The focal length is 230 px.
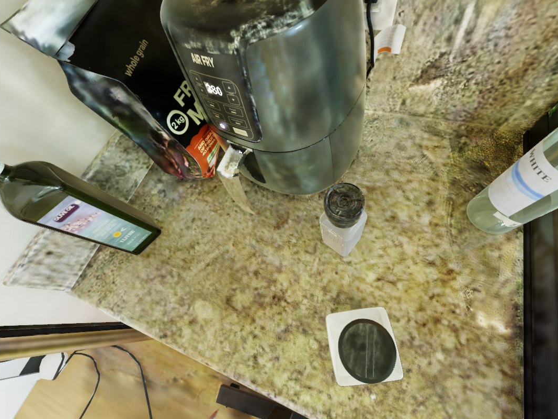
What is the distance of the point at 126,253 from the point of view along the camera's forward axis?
530mm

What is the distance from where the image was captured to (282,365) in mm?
375

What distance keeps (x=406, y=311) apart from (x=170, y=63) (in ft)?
1.908

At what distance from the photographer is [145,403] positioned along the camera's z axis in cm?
124.8

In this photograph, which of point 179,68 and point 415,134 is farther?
point 415,134

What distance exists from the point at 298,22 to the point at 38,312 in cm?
68.1

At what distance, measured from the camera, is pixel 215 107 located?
1.019 ft

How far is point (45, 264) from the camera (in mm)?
470

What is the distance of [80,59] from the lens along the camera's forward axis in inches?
13.31

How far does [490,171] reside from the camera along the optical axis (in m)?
0.421

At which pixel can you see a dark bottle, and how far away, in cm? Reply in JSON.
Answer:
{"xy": [114, 225], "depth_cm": 43.5}

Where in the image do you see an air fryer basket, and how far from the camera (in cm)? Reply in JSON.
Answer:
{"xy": [310, 173], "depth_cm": 38.4}

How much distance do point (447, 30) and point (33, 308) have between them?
2.929 ft

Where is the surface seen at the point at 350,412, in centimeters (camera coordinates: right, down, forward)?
(10.5, 29.3, 33.1)

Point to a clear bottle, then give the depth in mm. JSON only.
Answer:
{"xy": [535, 182], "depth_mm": 261}

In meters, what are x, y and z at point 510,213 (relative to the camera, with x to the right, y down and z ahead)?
(0.337, 0.006, 0.316)

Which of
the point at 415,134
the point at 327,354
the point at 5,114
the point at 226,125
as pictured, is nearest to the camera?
the point at 226,125

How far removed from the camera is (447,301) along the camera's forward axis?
1.166 feet

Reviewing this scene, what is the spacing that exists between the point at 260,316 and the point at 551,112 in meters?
0.622
